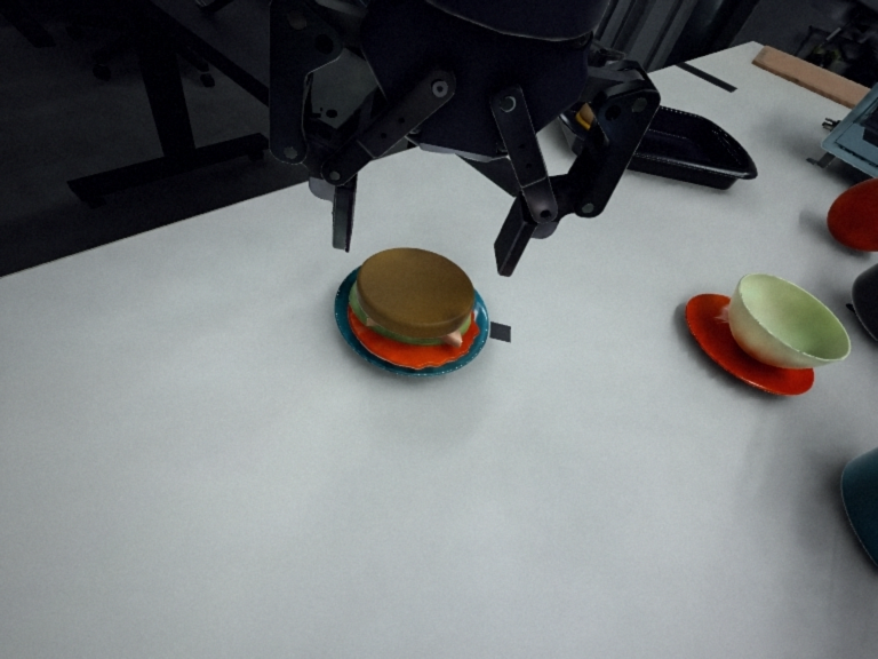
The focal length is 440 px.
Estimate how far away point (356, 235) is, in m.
0.327
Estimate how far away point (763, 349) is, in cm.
30.5
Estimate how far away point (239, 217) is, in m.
0.310
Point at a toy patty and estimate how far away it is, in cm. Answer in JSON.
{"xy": [436, 300], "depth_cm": 24.1}
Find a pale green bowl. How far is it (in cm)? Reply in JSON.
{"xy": [769, 327], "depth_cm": 34.9}
